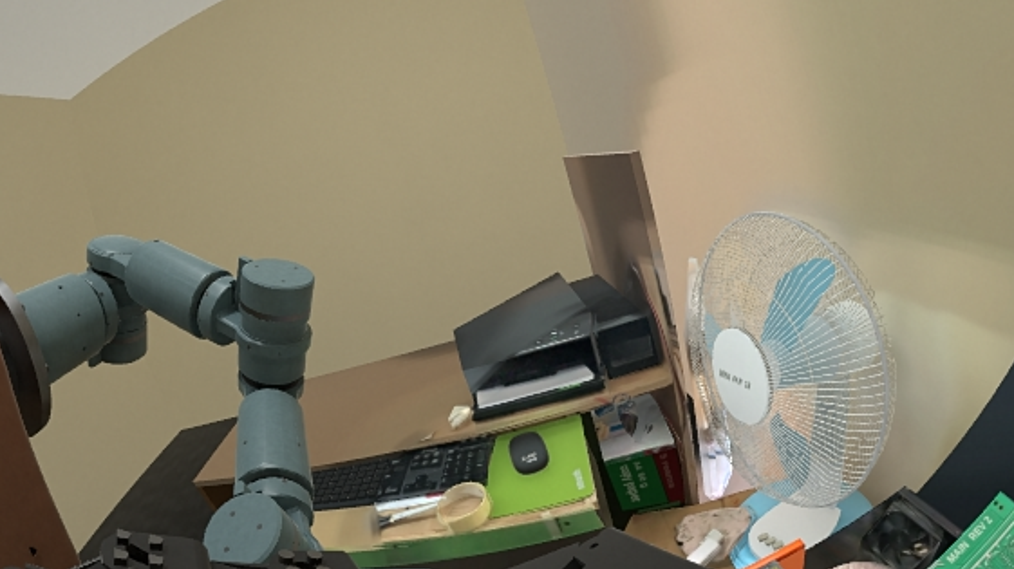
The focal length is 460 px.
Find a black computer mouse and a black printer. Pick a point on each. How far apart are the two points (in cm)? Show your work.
Black computer mouse: at (532, 457), depth: about 66.2 cm
Black printer: at (499, 351), depth: about 81.0 cm
Difference in the image plane: about 15.4 cm
Depth difference = 81.0 - 66.2 = 14.8 cm
Total distance = sqrt(difference in the image plane^2 + depth difference^2) = sqrt(15.4^2 + 14.8^2) = 21.4 cm
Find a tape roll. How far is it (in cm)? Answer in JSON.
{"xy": [454, 494], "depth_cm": 63.1}
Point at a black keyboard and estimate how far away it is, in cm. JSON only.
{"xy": [382, 479], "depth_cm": 71.7}
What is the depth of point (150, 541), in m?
0.06
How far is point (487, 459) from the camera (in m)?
0.70
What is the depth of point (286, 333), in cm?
38.5
